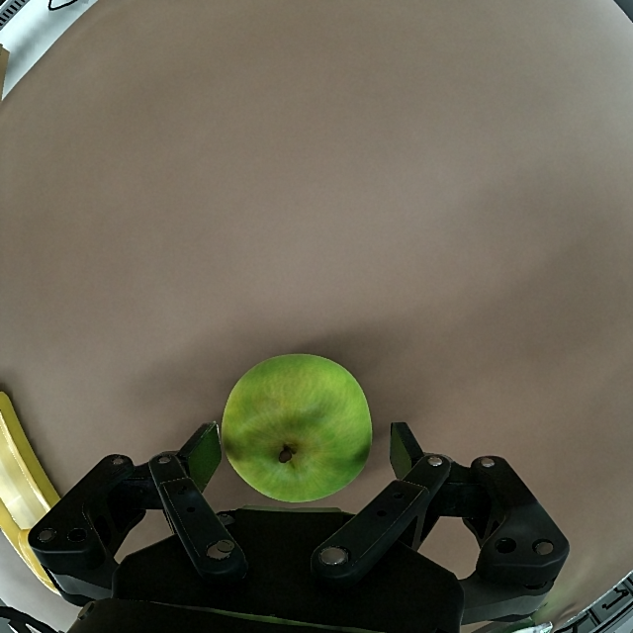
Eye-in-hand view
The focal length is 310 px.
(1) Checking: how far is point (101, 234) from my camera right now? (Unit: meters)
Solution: 0.196
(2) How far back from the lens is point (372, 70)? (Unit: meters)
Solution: 0.177
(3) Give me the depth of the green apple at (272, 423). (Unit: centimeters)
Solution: 13.2
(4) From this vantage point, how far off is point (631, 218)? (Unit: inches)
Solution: 6.8
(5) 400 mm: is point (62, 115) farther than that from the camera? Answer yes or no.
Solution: no
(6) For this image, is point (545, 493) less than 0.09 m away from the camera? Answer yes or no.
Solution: no
